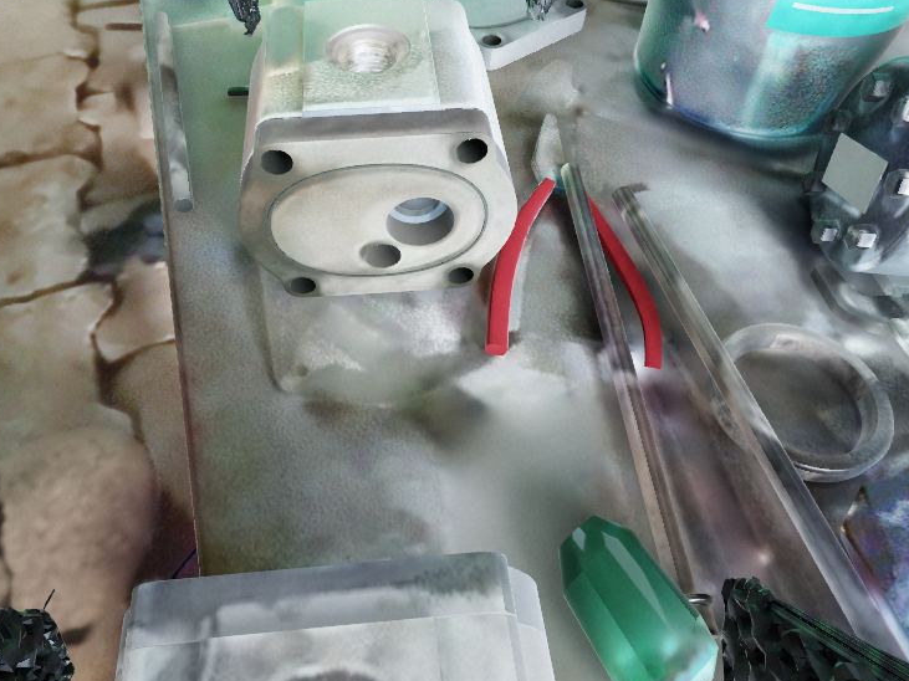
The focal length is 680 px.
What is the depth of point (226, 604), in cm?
13.3
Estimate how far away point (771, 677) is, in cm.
8.1
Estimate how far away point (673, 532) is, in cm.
21.5
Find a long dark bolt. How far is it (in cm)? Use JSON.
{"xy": [573, 188], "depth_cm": 30.2}
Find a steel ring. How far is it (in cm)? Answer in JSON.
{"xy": [776, 334], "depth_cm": 26.1}
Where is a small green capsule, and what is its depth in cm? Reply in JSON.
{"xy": [670, 664], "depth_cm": 17.7}
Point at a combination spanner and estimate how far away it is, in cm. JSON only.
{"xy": [849, 306], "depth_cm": 27.0}
